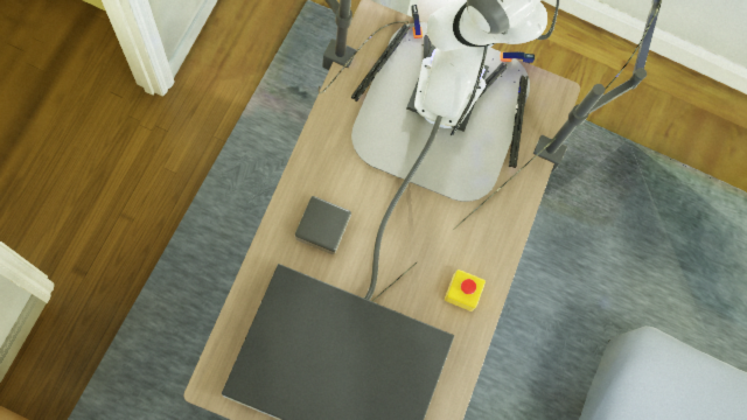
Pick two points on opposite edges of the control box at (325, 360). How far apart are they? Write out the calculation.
True size ~ 48.1 cm
Edges: (248, 329), (430, 403)
Size in pixels = sqrt((430 - 248)**2 + (403 - 329)**2) = 196 px
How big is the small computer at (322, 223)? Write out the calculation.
True size ~ 12.5 cm
Edges: (313, 247), (331, 203)
Size in pixels = sqrt((331 - 313)**2 + (247 - 203)**2) = 48 px
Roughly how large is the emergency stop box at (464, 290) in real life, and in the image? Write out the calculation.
True size ~ 8.9 cm
Edges: (458, 306), (471, 274)
Size in pixels = sqrt((471 - 458)**2 + (306 - 274)**2) = 35 px
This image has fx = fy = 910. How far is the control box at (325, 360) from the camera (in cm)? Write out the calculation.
Distance from the camera = focal length * true size / size in pixels = 910 * 48.1 / 196 = 223.3 cm
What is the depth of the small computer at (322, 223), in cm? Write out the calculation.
Distance from the camera = focal length * true size / size in pixels = 910 * 12.5 / 48 = 237.0 cm
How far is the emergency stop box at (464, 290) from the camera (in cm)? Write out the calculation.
Distance from the camera = focal length * true size / size in pixels = 910 * 8.9 / 35 = 231.4 cm
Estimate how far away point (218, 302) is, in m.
3.092
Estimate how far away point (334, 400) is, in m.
2.207
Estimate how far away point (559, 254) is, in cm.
323.4
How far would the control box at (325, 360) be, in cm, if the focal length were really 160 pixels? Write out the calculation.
Distance from the camera = focal length * true size / size in pixels = 160 * 48.1 / 196 = 39.3 cm
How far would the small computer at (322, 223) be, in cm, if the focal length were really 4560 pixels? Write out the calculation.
Distance from the camera = focal length * true size / size in pixels = 4560 * 12.5 / 48 = 1187.5 cm
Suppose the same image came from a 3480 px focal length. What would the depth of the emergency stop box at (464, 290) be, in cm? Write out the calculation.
Distance from the camera = focal length * true size / size in pixels = 3480 * 8.9 / 35 = 884.9 cm
